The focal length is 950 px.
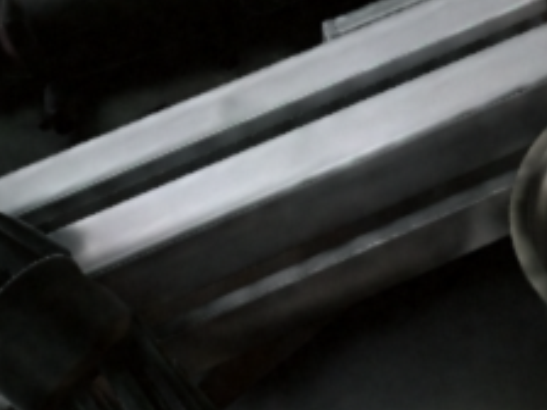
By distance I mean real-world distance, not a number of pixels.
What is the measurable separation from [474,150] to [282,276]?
0.157ft

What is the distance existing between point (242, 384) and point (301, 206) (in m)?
0.052

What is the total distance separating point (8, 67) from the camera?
0.951 ft

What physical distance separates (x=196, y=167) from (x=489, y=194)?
63 mm

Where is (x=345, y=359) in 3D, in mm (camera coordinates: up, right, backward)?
(-35, 16, -215)

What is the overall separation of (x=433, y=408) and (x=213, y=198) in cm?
6.5

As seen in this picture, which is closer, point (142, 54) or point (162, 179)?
point (162, 179)

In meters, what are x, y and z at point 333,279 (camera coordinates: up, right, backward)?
(-0.016, 0.013, -0.200)

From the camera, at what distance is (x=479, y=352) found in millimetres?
204

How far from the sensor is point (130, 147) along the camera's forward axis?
0.669 ft

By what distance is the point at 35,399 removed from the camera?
17.4 cm

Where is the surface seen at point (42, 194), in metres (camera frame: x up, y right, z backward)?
(0.002, -0.046, -0.202)

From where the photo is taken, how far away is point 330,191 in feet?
0.603

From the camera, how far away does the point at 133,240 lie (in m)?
0.184

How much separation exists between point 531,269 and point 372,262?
7.4 centimetres

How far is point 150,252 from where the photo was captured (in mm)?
182

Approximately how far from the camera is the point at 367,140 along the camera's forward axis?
0.600 feet

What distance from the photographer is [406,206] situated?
0.206 meters
